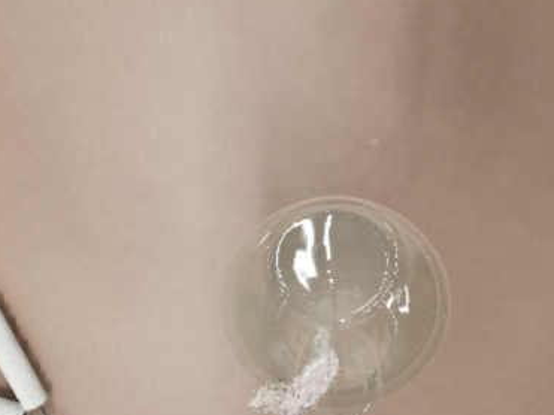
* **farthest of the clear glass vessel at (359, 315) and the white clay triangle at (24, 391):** the white clay triangle
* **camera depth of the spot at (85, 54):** 0.21 m
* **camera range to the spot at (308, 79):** 0.20 m
